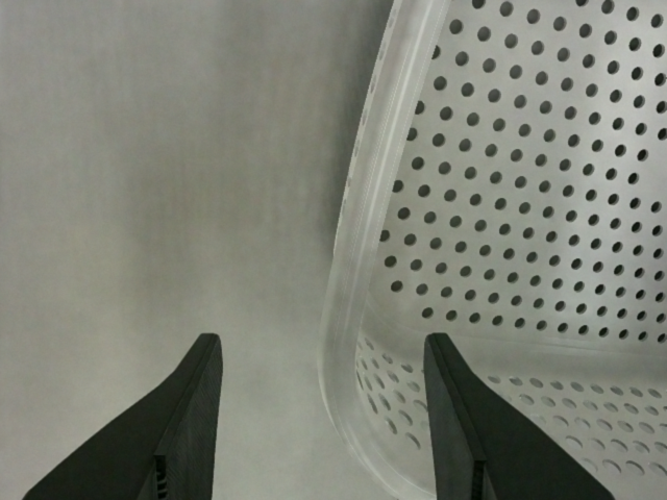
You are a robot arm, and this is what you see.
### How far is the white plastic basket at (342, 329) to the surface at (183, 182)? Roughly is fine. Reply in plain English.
It comes to 10 cm.

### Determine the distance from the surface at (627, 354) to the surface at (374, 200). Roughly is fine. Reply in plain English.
roughly 22 cm

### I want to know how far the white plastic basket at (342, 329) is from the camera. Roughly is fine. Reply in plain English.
21 cm from the camera.

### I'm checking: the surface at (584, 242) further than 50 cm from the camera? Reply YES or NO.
NO

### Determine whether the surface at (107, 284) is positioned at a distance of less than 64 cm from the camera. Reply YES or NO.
YES

